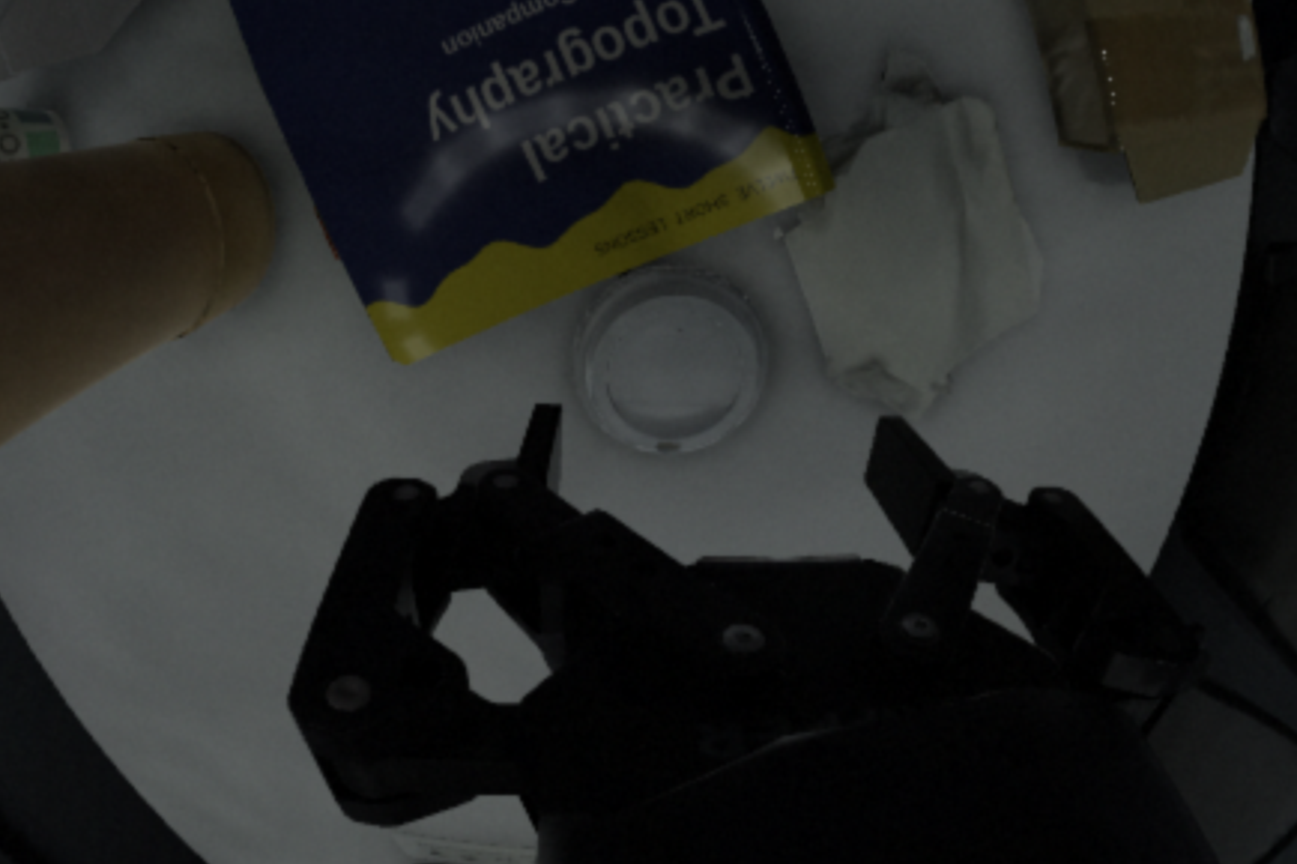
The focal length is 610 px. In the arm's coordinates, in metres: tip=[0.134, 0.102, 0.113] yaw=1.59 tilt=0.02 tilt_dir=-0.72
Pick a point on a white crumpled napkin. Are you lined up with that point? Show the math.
White crumpled napkin: at (912, 234)
Where the gripper would land: (685, 324)
Gap right in the picture ≈ 0.100 m
Gap up in the picture ≈ 0.047 m
Picture right, in the arm's axes = (cos(yaw), sin(yaw)) = (cos(1.59), sin(1.59)) = (-0.019, 1.000)
Picture up, in the arm's axes = (-sin(yaw), cos(yaw)) = (-1.000, -0.019)
Move = gap right × picture right + gap up × picture up = 0.100 × (-0.019, 1.000) + 0.047 × (-1.000, -0.019) = (-0.049, 0.099) m
New position = tip + move = (0.134, 0.102) + (-0.049, 0.099) = (0.085, 0.201) m
Length of the move = √((-0.049)² + 0.099²) = 0.110 m
Lined up (within 0.02 m)? 0.110 ≥ 0.02, so no
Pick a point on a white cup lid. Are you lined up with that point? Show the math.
White cup lid: at (638, 345)
Where the gripper would land: (685, 324)
Gap right in the picture ≈ -0.019 m
Gap up in the picture ≈ -0.011 m
Picture right, in the arm's axes = (cos(yaw), sin(yaw)) = (cos(1.59), sin(1.59)) = (-0.019, 1.000)
Picture up, in the arm's axes = (-sin(yaw), cos(yaw)) = (-1.000, -0.019)
Move = gap right × picture right + gap up × picture up = -0.019 × (-0.019, 1.000) + (-0.011) × (-1.000, -0.019) = (0.011, -0.019) m
New position = tip + move = (0.134, 0.102) + (0.011, -0.019) = (0.145, 0.083) m
Length of the move = √(0.011² + (-0.019)²) = 0.022 m
Lined up (within 0.02 m)? 0.022 ≥ 0.02, so no
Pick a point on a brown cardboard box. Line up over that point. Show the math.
Brown cardboard box: at (1178, 73)
Where the gripper would land: (685, 324)
Gap right in the picture ≈ 0.219 m
Gap up in the picture ≈ 0.150 m
Picture right, in the arm's axes = (cos(yaw), sin(yaw)) = (cos(1.59), sin(1.59)) = (-0.019, 1.000)
Picture up, in the arm's axes = (-sin(yaw), cos(yaw)) = (-1.000, -0.019)
Move = gap right × picture right + gap up × picture up = 0.219 × (-0.019, 1.000) + 0.150 × (-1.000, -0.019) = (-0.154, 0.216) m
New position = tip + move = (0.134, 0.102) + (-0.154, 0.216) = (-0.020, 0.318) m
Length of the move = √((-0.154)² + 0.216²) = 0.265 m
Already lined up (within 0.02 m)? 0.265 ≥ 0.02, so no
